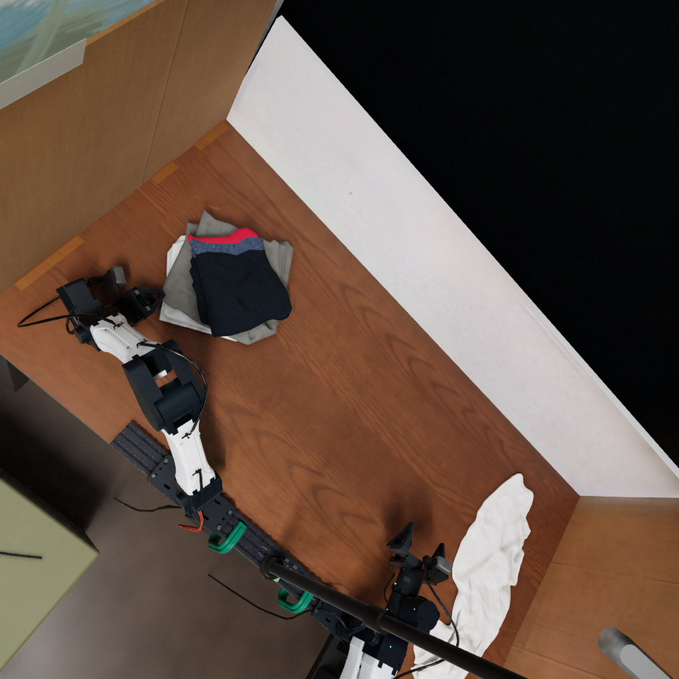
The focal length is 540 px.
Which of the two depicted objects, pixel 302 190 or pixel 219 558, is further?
pixel 219 558

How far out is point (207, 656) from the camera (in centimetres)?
183.1

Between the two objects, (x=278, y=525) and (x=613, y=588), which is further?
(x=613, y=588)

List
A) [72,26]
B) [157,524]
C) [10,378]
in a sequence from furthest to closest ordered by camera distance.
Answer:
[157,524] > [10,378] > [72,26]

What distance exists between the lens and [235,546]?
1.208 metres

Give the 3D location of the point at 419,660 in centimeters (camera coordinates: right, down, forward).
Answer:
(20.5, 82.5, 138.5)

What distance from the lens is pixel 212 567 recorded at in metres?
1.897

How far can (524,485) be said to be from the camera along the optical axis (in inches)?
66.54

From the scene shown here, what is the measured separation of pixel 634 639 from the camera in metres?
1.307

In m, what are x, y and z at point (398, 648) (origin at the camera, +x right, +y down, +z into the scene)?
(0.124, 0.647, 1.131)

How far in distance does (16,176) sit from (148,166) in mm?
469

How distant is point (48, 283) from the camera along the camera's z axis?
1151mm

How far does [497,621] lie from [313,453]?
2.374 ft

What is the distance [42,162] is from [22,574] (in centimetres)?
93.6

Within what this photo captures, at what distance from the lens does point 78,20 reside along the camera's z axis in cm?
64.0

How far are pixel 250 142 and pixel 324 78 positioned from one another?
1.139 feet

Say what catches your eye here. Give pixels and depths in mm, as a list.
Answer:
- white folded cloth (177,314): 1253 mm
- dark folded clothing (235,292): 1249 mm
- white crumpled clothing (496,560): 1552 mm

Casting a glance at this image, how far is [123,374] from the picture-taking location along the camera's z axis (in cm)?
118.6
